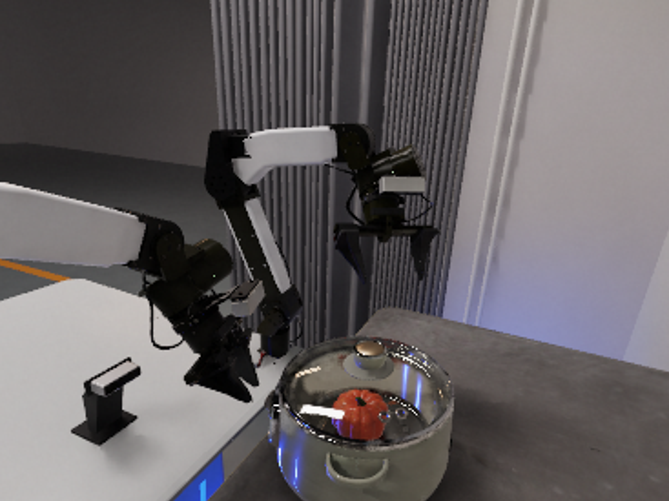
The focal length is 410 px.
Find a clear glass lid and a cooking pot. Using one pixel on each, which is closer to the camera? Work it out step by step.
Clear glass lid: pixel (387, 401), depth ≈ 50.2 cm
Cooking pot: pixel (332, 476), depth ≈ 43.9 cm
Depths: 43.9 < 50.2
Closer: cooking pot
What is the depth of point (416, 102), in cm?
153.8
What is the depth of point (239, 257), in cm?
209.2
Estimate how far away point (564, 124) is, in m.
1.401
